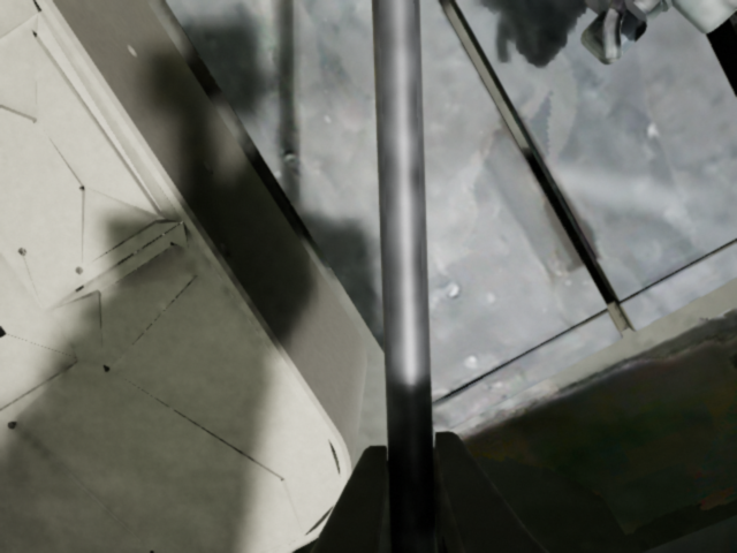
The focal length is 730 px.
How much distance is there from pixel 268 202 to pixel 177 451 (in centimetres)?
20.6

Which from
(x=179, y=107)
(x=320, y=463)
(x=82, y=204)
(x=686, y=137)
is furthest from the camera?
(x=179, y=107)

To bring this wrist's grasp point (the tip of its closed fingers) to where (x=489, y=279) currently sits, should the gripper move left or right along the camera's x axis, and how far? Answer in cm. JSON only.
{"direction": "right", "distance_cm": 4.0}

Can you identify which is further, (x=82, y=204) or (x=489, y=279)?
(x=82, y=204)

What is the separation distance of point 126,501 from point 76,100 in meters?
0.22

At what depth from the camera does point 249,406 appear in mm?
399

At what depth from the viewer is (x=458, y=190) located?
27.7 cm

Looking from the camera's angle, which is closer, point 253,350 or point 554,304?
point 554,304

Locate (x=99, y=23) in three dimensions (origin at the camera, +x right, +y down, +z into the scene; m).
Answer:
(-0.148, -0.139, 0.404)

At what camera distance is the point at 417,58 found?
0.10 metres

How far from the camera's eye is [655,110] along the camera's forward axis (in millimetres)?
268

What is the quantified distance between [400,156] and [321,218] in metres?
0.18

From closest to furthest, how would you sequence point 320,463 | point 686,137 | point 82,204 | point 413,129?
point 413,129 → point 686,137 → point 82,204 → point 320,463

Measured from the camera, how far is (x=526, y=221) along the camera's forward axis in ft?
0.91

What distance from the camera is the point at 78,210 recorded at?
1.236ft

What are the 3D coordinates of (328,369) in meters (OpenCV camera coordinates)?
(-0.024, 0.057, 0.448)

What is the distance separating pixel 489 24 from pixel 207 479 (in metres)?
0.28

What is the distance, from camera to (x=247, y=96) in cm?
27.3

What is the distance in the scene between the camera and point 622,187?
0.27m

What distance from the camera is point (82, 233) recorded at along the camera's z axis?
38.0 cm

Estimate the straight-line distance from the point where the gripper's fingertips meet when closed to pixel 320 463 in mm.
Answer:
300

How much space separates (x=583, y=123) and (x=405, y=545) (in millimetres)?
200

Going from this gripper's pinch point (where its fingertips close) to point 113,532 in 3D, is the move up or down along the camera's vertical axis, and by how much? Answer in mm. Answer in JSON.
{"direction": "down", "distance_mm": 116}

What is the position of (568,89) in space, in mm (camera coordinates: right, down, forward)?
(73, -68, 267)

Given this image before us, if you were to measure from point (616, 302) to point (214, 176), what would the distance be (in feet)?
0.85

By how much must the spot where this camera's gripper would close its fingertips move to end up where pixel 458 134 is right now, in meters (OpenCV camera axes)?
(0.027, -0.083, 0.158)
